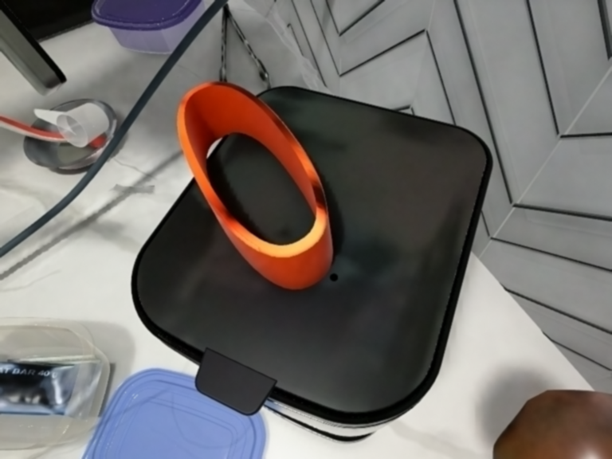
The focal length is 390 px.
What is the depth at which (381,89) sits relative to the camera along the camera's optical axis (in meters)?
0.46

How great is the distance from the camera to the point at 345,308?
6.08 inches

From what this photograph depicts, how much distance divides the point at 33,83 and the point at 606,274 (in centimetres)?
36.1

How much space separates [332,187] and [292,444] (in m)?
0.28

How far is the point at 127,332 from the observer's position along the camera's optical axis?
0.43m

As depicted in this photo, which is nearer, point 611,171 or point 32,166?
point 611,171

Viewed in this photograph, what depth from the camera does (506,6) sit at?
263 mm

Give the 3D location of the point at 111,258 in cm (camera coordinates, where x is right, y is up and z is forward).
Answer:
(-23.6, -3.5, 47.5)

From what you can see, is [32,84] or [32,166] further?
[32,166]

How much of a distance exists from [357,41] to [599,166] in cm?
29.9

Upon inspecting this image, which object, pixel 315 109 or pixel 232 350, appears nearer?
pixel 232 350

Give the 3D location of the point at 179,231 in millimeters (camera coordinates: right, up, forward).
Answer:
(-59, -1, 181)

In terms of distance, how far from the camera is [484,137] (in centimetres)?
33.9

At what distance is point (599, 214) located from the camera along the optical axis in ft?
0.89

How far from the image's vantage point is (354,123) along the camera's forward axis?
0.21m

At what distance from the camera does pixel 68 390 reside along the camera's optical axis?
36.6 cm

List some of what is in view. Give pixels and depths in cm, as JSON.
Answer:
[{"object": "red-white spoon", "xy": [45, 135], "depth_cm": 55.1}, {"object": "translucent scoop", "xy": [78, 126], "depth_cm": 56.8}, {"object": "dark blue-grey cable", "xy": [106, 155], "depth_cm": 43.5}, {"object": "orange ring", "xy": [307, 264], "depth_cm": 14.6}, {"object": "purple lid", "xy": [139, 14], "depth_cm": 62.5}]

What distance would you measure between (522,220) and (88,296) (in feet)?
1.52
